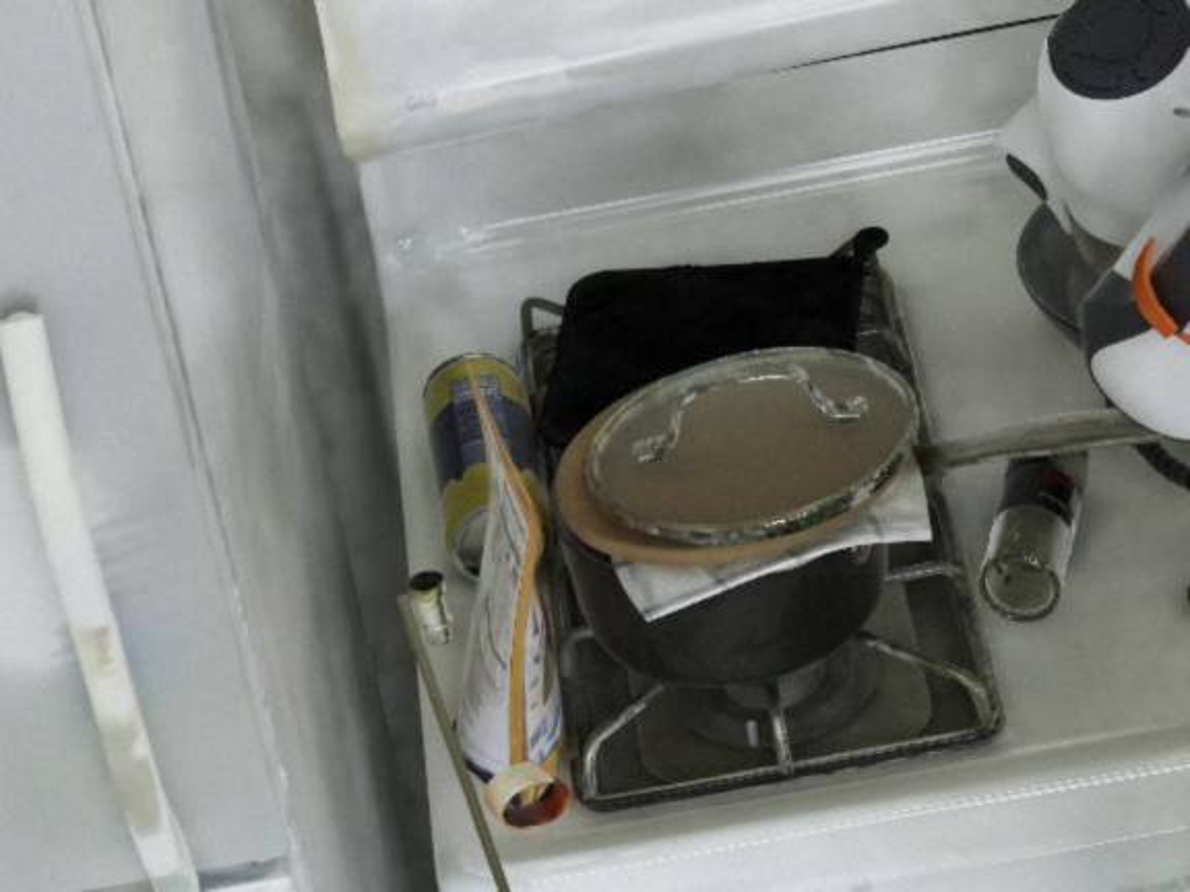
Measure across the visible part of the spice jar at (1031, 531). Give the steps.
Actual span ≈ 4.1 cm
Edge pixels: (994, 523), (1072, 540)
Span in pixels = √((1072 − 994)² + (540 − 523)²) = 80 px
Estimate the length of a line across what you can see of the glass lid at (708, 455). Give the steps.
Actual span ≈ 16.8 cm
Edge pixels: (586, 480), (918, 413)
Span in pixels = √((918 − 586)² + (480 − 413)²) = 339 px
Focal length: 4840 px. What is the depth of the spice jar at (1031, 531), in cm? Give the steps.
Depth = focal length × actual span ÷ span in pixels = 4840 × 4.1 ÷ 80 = 248.1 cm
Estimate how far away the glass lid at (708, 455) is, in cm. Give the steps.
Depth = focal length × actual span ÷ span in pixels = 4840 × 16.8 ÷ 339 = 239.9 cm
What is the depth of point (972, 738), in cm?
242.1
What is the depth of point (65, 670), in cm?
219.0
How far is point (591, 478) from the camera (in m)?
2.419
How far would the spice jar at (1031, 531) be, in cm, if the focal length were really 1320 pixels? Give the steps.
Depth = focal length × actual span ÷ span in pixels = 1320 × 4.1 ÷ 80 = 67.6 cm
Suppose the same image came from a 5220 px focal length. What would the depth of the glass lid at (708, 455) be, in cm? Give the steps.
Depth = focal length × actual span ÷ span in pixels = 5220 × 16.8 ÷ 339 = 258.7 cm
